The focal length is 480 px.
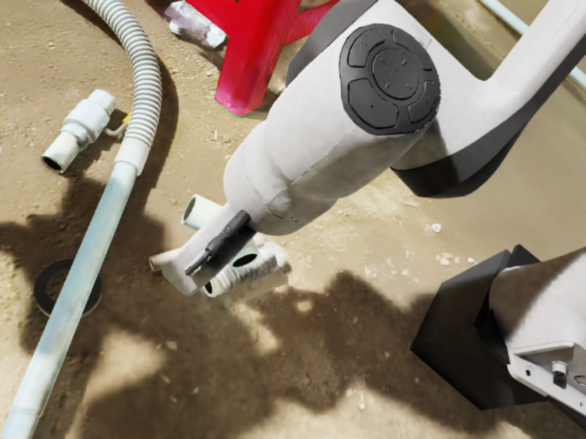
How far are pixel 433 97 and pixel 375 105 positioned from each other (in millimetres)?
41

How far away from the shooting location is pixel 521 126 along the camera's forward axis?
1.169 feet

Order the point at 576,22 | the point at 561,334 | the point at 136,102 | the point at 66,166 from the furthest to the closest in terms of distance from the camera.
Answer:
the point at 136,102, the point at 66,166, the point at 561,334, the point at 576,22

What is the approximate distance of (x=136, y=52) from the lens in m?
0.650

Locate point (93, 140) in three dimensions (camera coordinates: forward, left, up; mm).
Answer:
(617, 257, 102)

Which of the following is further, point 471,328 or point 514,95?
point 471,328

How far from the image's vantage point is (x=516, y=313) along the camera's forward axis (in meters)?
0.571

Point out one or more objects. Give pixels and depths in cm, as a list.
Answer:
- pale valve fitting (81,129): 59.5 cm
- plastic pipe (139,150): 60.5 cm
- dark tape roll (54,269): 54.2 cm

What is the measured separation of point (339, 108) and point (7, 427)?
0.430 meters

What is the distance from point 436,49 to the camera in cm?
35.5

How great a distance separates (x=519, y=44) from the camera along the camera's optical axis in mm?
370

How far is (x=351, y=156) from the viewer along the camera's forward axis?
0.940ft

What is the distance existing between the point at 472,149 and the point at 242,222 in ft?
0.602

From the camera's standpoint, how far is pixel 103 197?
0.571 meters

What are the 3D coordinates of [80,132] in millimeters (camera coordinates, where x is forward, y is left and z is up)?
(592, 262, 107)

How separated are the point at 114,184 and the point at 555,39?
1.559 feet

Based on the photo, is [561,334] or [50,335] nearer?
[50,335]

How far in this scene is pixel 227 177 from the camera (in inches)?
15.44
